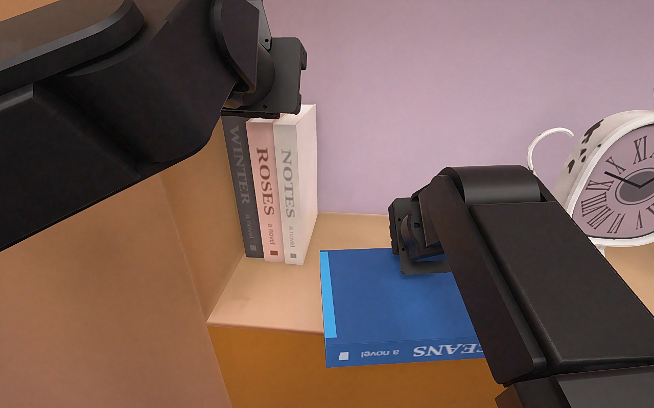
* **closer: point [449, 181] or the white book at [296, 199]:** point [449, 181]
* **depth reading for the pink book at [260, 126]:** 361 mm
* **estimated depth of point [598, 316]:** 139 mm
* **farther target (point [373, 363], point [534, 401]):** point [373, 363]
